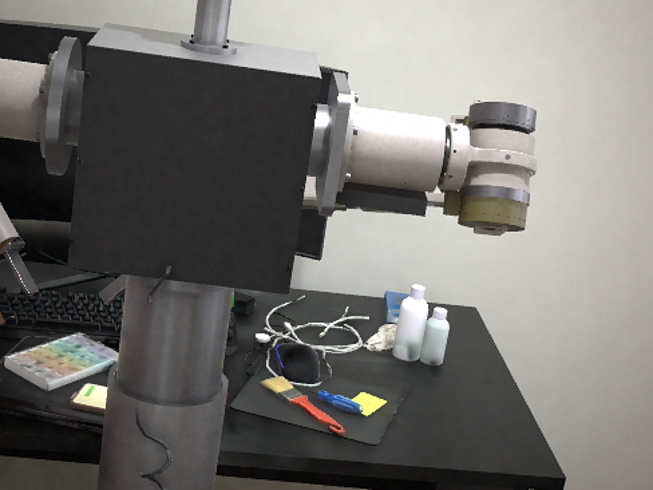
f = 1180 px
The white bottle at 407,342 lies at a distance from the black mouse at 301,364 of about 0.25 m.
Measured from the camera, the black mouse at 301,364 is 2.03 m away.
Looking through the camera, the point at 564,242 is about 2.56 m away.
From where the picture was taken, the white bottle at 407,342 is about 2.19 m away.
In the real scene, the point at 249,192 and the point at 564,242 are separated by 1.31 m, point to point.
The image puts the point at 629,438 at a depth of 2.72 m.
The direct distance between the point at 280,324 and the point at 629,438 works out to 0.95 m.
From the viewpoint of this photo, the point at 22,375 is 1.86 m away.
